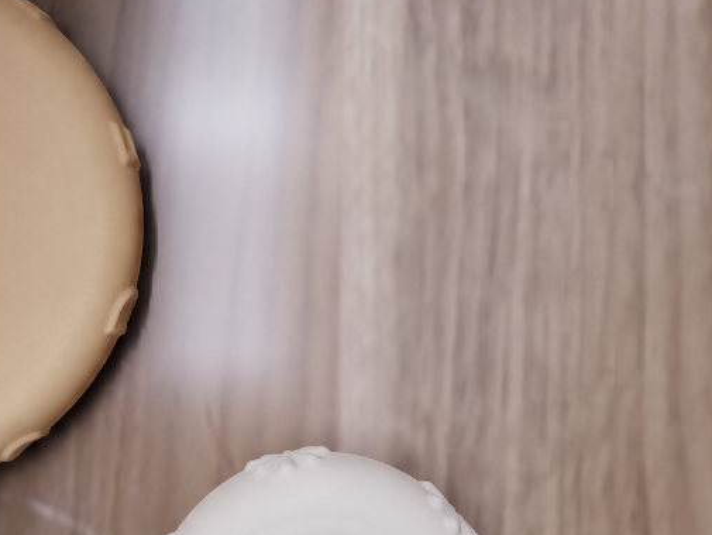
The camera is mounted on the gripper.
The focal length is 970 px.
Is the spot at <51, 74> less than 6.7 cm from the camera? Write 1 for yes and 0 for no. 0
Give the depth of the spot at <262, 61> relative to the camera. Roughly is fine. The camera is 18 cm from the spot at <262, 61>.
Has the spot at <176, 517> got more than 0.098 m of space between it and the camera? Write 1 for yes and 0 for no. 1
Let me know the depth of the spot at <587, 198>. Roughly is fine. It's roughly 18 cm from the lens.
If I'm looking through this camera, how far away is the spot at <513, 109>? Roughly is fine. The spot at <513, 109> sits about 18 cm away.
